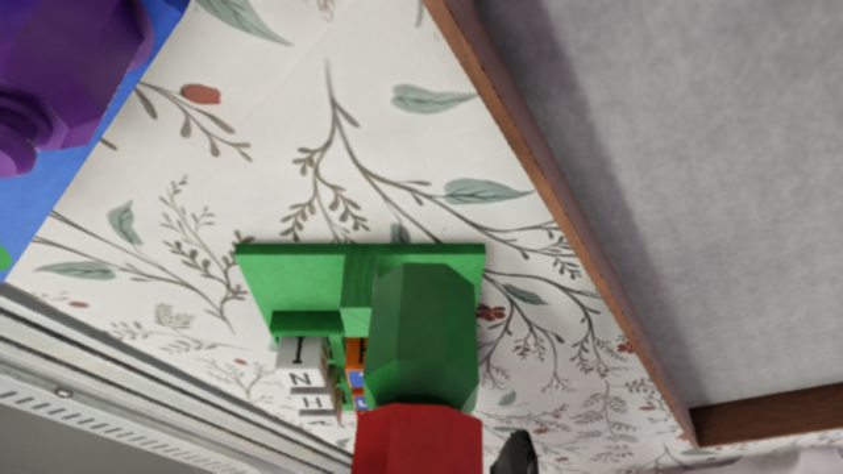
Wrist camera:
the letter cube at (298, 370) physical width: 0.024 m
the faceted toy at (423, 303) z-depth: 0.108 m
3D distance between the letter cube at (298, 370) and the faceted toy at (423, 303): 0.148 m
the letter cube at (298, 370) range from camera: 0.238 m
